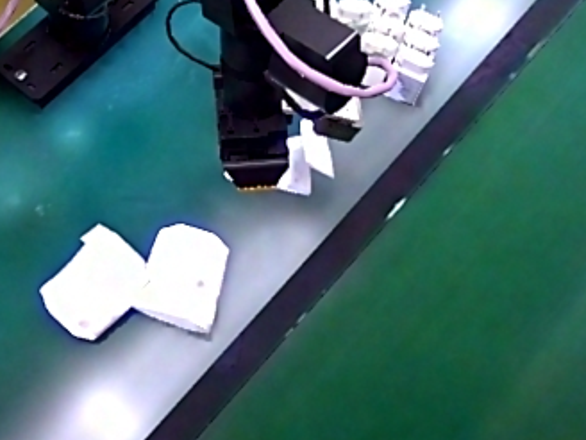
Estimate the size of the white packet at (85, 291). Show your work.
Actual span ≈ 9.9 cm
Edges: (59, 319), (130, 247)
Span in pixels = √((130 − 59)² + (319 − 247)²) = 101 px
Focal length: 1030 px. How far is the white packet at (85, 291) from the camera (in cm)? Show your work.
Depth = focal length × actual span / span in pixels = 1030 × 9.9 / 101 = 101.0 cm
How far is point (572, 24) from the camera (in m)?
1.176
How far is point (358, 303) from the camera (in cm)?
101.9
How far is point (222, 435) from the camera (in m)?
0.957
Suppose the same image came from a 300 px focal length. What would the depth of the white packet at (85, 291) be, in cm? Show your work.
Depth = focal length × actual span / span in pixels = 300 × 9.9 / 101 = 29.4 cm
